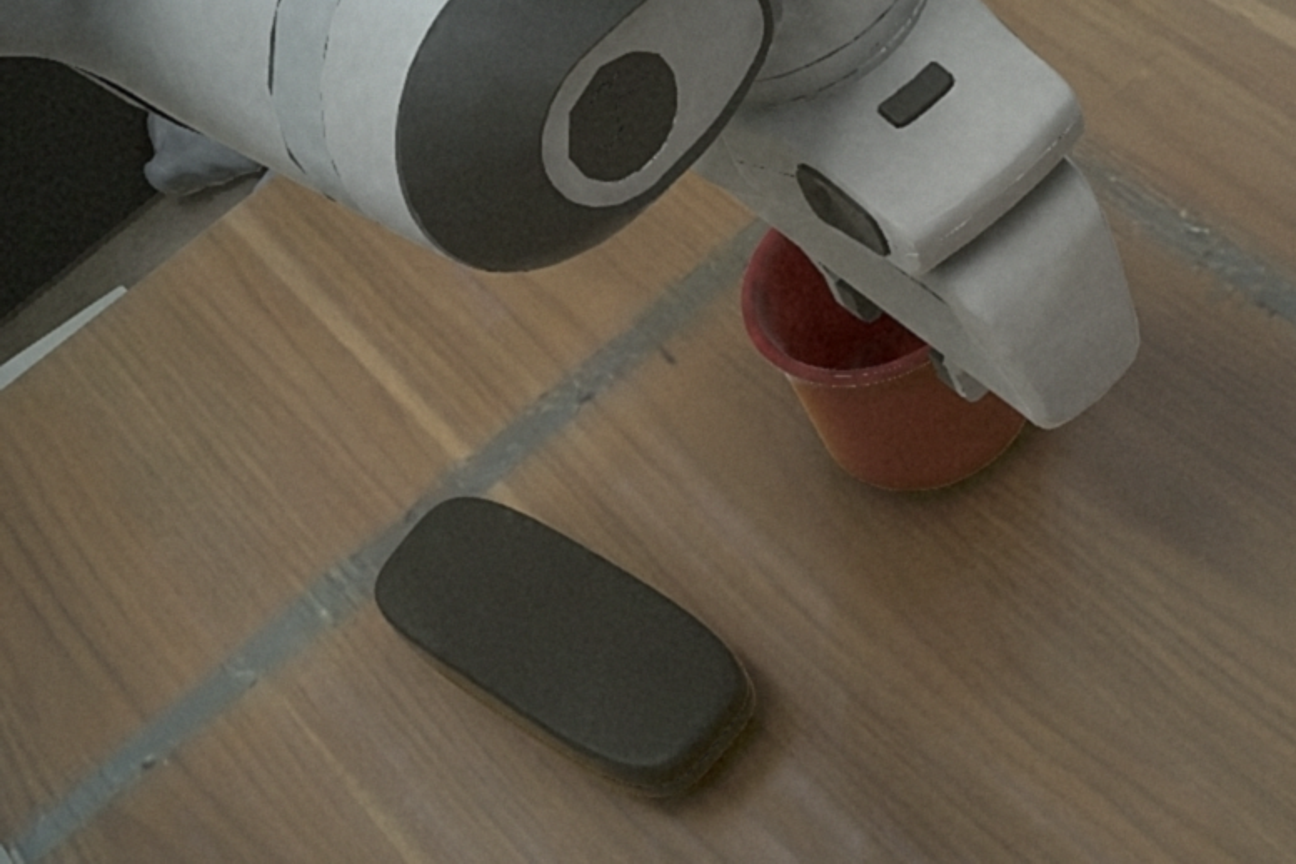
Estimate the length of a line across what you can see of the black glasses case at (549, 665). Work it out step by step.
Real size ~ 6.4 cm
Edge pixels: (511, 723), (617, 565)
Size in pixels = sqrt((617 - 511)**2 + (723 - 565)**2) = 190 px
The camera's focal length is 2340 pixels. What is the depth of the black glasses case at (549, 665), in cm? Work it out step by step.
Depth = focal length * real size / size in pixels = 2340 * 6.4 / 190 = 78.8 cm
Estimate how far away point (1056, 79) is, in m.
0.611
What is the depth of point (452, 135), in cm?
51.6
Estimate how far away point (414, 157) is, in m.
0.519
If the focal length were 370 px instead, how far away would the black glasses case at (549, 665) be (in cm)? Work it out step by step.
Depth = focal length * real size / size in pixels = 370 * 6.4 / 190 = 12.5 cm
